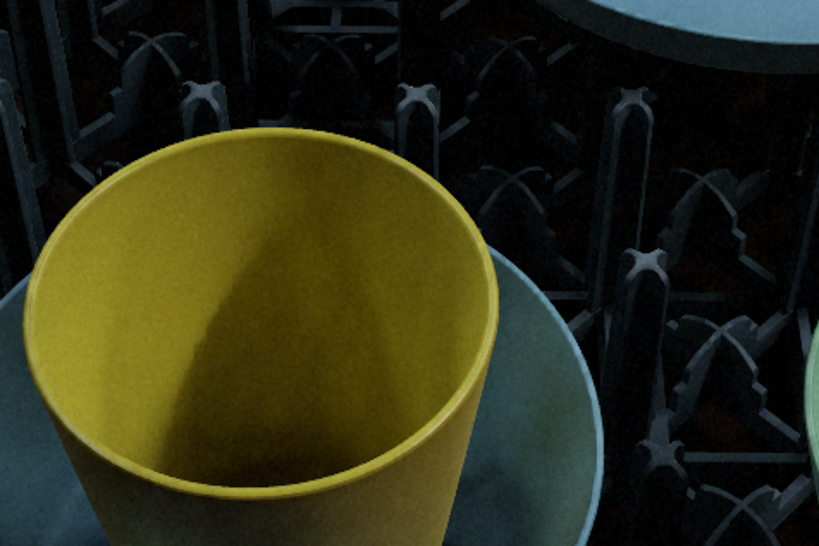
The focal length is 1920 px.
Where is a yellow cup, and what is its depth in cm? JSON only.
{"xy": [255, 438], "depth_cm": 38.5}
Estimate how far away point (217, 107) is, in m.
0.47
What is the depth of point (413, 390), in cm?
36.1
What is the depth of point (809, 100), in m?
0.54
